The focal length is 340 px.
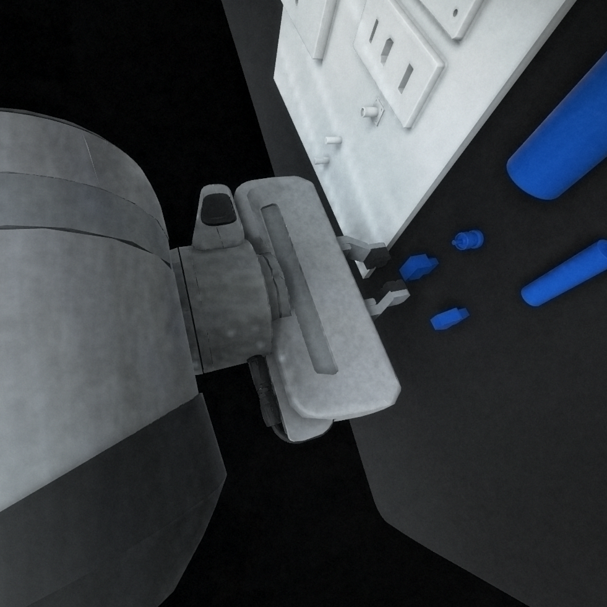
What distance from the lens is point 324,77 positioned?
39.3 cm

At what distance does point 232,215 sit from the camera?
23.5 cm

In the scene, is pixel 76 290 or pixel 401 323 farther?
pixel 401 323

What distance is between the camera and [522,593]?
274mm

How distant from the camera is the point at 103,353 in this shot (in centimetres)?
9.3

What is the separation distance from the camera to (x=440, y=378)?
12.49 inches

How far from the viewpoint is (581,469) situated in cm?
21.1

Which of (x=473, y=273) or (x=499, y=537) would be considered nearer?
(x=473, y=273)

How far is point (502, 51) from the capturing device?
0.199m

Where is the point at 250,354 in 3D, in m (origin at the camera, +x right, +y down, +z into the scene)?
(-0.035, 0.034, 0.220)

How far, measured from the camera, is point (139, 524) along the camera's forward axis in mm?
81

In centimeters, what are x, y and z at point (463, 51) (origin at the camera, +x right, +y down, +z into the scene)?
(10.5, -16.6, 22.2)

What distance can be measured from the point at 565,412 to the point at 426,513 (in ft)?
0.791

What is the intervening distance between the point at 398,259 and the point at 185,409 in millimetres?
281

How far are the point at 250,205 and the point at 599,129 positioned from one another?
199mm

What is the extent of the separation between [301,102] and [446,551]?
1.885ft

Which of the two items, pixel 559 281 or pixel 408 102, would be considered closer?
pixel 559 281
